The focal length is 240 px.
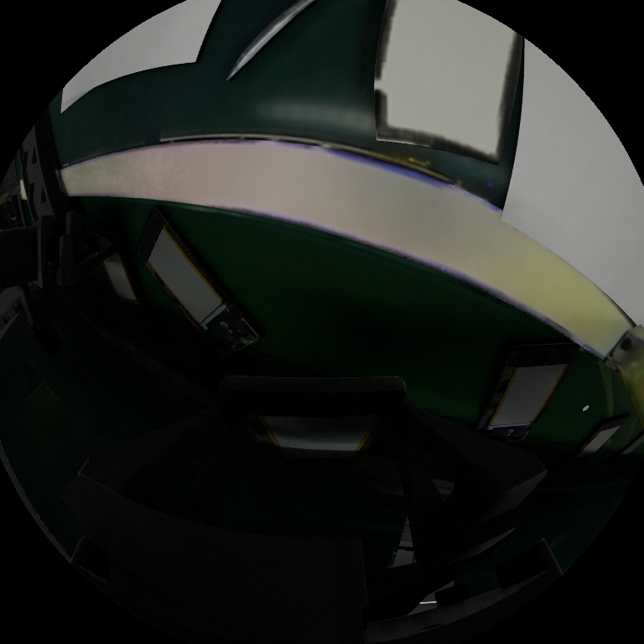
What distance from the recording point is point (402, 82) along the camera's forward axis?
66 mm

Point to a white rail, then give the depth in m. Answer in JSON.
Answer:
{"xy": [239, 184], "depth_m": 0.120}

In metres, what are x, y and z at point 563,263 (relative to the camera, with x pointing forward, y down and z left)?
(0.085, -0.033, -0.139)

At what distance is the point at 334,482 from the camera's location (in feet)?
0.994

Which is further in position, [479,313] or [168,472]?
[479,313]

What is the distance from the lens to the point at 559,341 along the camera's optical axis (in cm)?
12.1

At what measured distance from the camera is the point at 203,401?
1.110 ft

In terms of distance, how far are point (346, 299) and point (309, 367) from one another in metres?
0.089

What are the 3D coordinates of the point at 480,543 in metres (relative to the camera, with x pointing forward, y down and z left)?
(0.034, 0.060, -0.043)

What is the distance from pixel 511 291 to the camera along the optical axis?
10.8 centimetres

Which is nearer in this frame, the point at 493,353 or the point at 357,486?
the point at 493,353

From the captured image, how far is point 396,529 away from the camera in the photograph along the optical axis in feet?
0.841

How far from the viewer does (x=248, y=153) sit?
4.22 inches

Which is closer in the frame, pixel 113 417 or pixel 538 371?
pixel 538 371

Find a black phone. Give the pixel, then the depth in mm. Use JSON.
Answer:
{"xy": [135, 314], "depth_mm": 259}

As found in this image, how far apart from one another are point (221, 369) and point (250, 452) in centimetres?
14.0

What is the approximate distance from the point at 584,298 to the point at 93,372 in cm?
68.6

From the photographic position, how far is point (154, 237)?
177 mm

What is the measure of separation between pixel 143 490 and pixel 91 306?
0.577 metres
